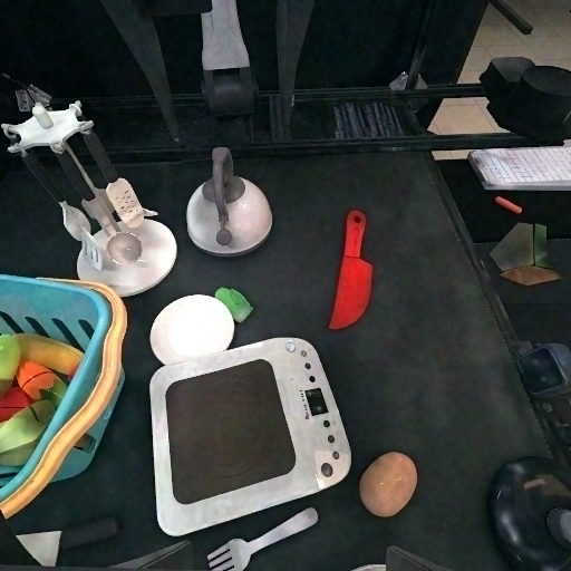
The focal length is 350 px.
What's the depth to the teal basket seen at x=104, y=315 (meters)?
0.294 m.

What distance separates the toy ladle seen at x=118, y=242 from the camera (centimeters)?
42.8 cm.

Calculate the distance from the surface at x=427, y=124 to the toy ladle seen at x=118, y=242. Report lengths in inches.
29.6 in.

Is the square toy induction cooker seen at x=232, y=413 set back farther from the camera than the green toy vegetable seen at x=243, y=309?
No.

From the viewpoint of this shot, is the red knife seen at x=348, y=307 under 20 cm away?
No.

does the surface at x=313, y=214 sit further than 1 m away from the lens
No.

